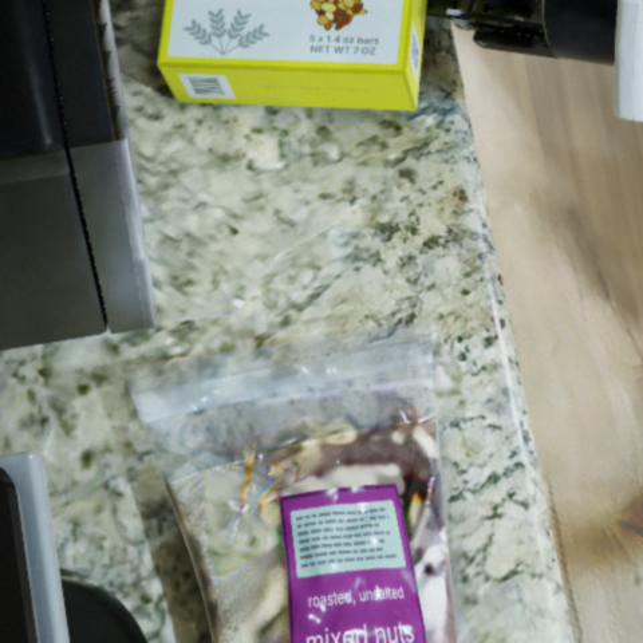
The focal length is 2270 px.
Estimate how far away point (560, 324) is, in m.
2.126
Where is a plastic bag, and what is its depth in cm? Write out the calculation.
Location: (247, 464)
Endpoints: (171, 504), (441, 481)
Span in pixels = sqrt((441 - 171)^2 + (504 - 481)^2) = 271 px
True span: about 13.8 cm
Depth = focal length * true span / span in pixels = 2270 * 13.8 / 271 = 115.6 cm
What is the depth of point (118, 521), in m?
1.172
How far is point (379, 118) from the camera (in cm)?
124.4
